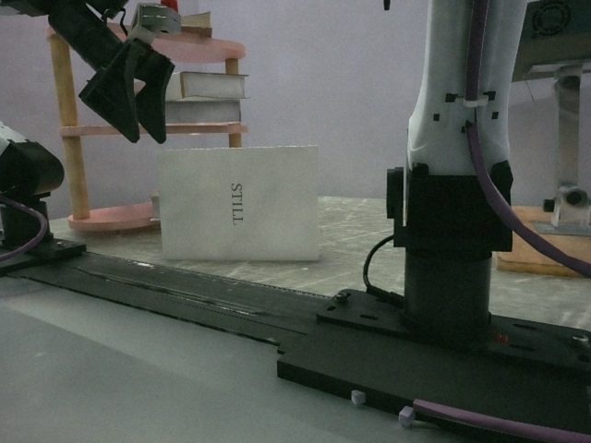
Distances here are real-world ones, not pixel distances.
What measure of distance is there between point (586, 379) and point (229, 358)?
0.238 m

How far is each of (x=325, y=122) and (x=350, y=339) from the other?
93.3cm

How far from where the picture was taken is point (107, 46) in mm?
555

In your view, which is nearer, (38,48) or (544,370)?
(544,370)

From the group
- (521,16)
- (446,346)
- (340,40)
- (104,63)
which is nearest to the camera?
(521,16)

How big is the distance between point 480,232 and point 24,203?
613mm

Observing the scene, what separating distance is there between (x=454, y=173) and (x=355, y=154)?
0.873 metres

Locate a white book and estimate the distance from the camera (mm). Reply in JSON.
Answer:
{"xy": [207, 215], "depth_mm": 585}

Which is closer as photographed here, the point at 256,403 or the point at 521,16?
the point at 521,16

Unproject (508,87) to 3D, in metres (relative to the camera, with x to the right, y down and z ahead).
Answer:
(0.124, -0.078, 0.251)

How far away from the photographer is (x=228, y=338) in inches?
14.09

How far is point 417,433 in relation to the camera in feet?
0.794

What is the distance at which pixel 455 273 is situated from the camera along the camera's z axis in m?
0.302

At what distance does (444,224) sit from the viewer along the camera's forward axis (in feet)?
1.083

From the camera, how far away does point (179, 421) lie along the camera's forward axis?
25.4cm

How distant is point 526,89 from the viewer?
93.5 centimetres

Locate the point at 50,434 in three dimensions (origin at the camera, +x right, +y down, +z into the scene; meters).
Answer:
(-0.145, 0.126, 0.245)

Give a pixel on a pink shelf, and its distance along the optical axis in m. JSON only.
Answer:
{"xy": [65, 103], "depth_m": 0.723}

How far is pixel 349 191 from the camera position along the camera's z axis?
1.182 metres
